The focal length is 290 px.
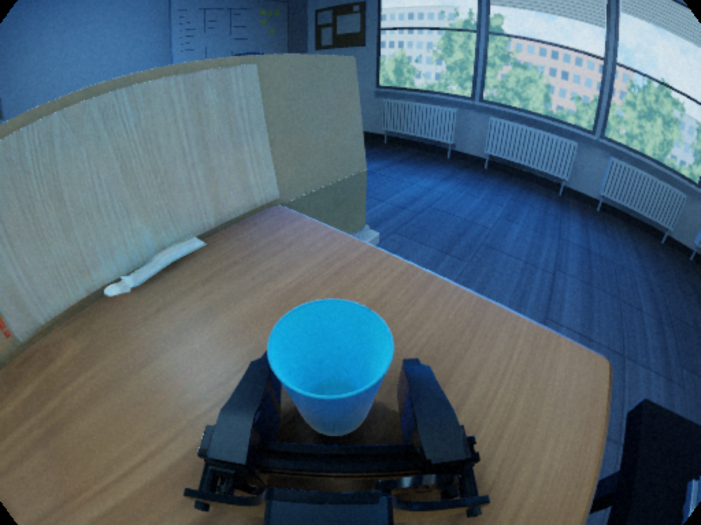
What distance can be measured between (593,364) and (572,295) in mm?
1577

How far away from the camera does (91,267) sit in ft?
0.56

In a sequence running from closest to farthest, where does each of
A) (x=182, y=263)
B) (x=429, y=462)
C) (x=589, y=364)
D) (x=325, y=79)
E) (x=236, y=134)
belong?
(x=429, y=462), (x=589, y=364), (x=182, y=263), (x=236, y=134), (x=325, y=79)

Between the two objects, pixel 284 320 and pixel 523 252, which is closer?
pixel 284 320

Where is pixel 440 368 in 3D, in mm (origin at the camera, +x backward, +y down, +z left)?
(-147, 58, -49)

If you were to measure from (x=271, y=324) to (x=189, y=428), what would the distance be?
8.0 cm

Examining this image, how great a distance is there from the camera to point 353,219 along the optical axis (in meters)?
0.45

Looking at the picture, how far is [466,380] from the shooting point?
139 millimetres

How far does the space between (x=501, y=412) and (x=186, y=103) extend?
317 millimetres

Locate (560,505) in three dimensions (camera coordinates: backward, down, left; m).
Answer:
(-0.075, 0.111, -0.096)

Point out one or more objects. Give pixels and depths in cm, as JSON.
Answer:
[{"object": "blue plastic cup", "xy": [340, 334], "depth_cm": 12.1}, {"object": "whitish flat strip", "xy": [158, 260], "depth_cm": 21.5}]

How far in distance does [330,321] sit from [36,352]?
0.24m

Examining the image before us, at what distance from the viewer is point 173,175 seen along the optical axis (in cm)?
21.3

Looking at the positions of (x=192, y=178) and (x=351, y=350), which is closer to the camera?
(x=351, y=350)

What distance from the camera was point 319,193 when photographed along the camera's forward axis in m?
0.36

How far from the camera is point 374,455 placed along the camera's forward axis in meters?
0.09

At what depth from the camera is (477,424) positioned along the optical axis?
11.8cm

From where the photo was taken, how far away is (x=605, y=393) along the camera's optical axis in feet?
0.39
